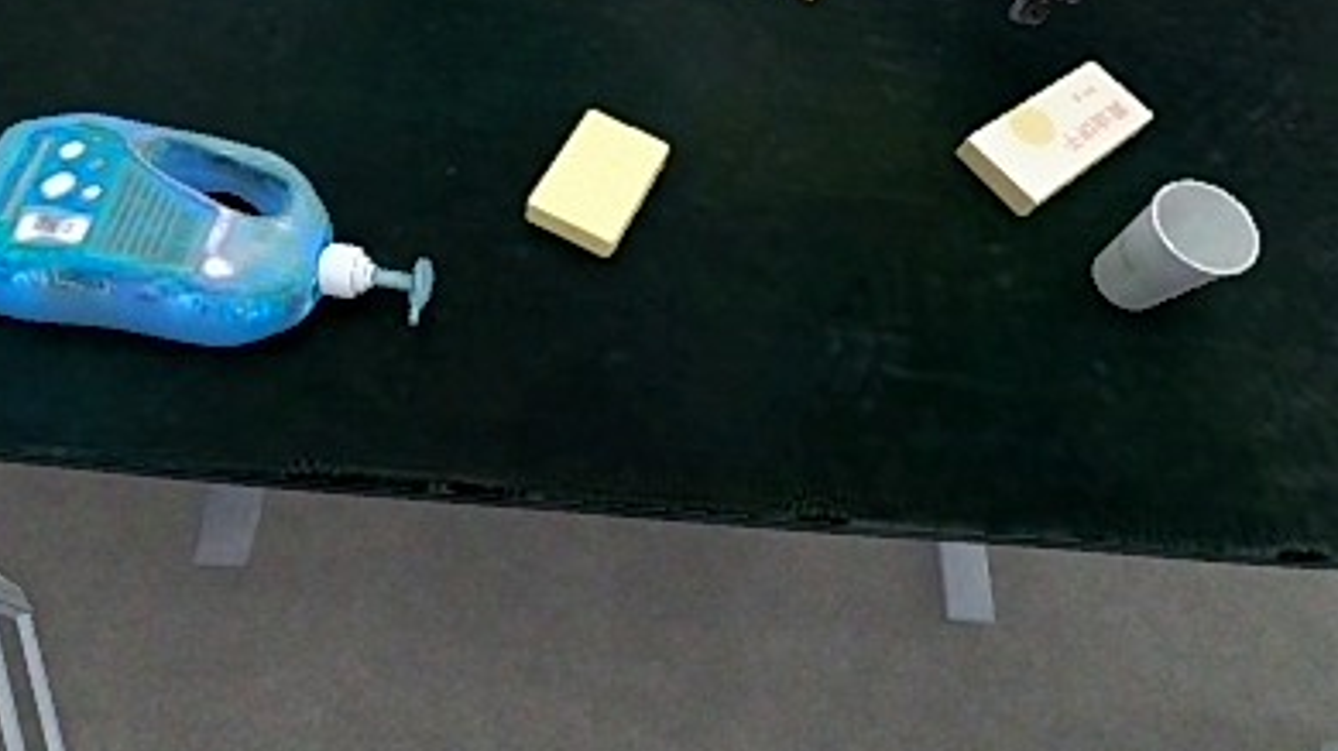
### In this picture, how far from the camera is the yellow sponge?
69.8cm

### Would you say the yellow sponge is wider than 10cm? Answer yes or no.
no

### From the camera, how far is the blue pump bottle at (145, 262)?
60.6cm

